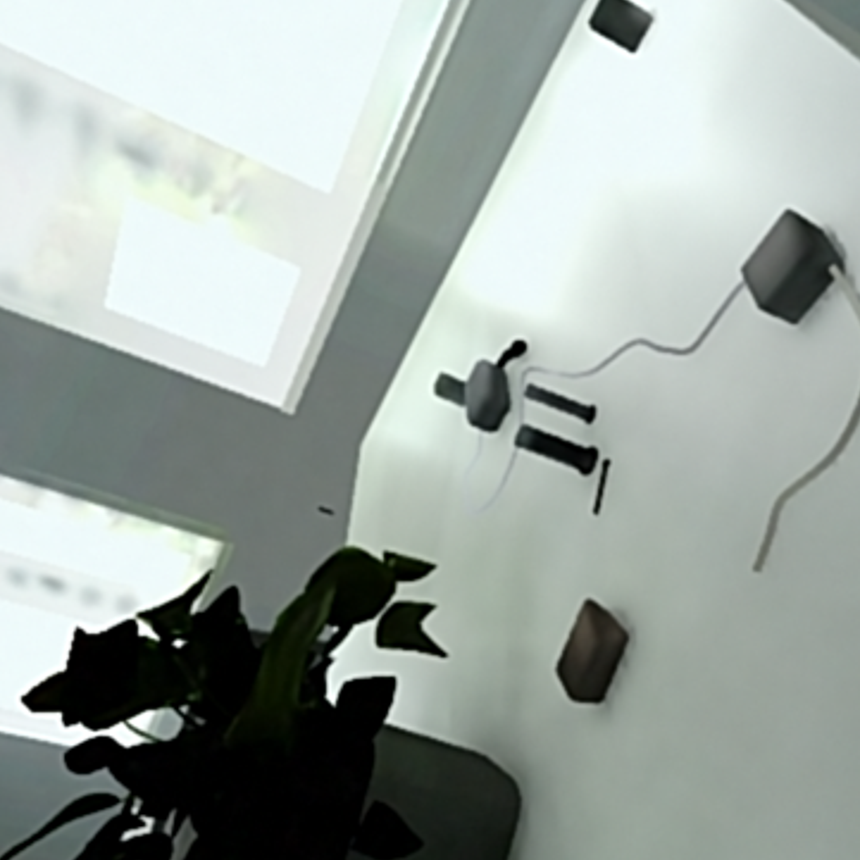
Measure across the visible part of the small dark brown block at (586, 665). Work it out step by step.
True span ≈ 6.5 cm
Edge pixels: (572, 700), (609, 613)
Apparent span = √((609 − 572)² + (700 − 613)²) = 95 px
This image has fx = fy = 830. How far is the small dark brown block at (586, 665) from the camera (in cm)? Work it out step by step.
Depth = focal length × true span / apparent span = 830 × 6.5 / 95 = 56.8 cm
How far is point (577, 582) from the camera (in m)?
0.683
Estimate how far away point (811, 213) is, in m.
0.547
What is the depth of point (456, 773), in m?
0.629
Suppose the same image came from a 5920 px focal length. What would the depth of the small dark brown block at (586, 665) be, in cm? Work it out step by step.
Depth = focal length × true span / apparent span = 5920 × 6.5 / 95 = 405.1 cm
